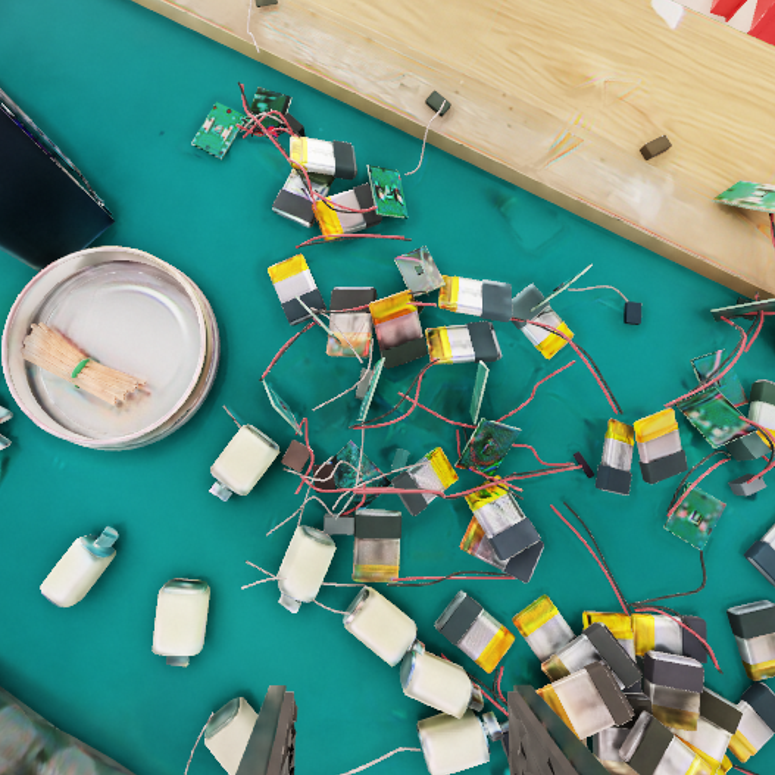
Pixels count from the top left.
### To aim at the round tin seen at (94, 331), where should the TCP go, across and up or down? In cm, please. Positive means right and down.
[-12.9, -12.3]

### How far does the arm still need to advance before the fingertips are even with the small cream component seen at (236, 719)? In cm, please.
7.0

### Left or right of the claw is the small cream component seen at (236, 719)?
left

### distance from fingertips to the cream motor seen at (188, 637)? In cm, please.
10.6

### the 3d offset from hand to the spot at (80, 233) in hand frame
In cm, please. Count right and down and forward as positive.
[-13.4, -16.7, +7.2]

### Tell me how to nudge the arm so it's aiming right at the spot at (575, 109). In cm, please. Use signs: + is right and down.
[+10.0, -23.1]

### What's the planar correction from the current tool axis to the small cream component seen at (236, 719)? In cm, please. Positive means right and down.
[-5.6, +3.9]

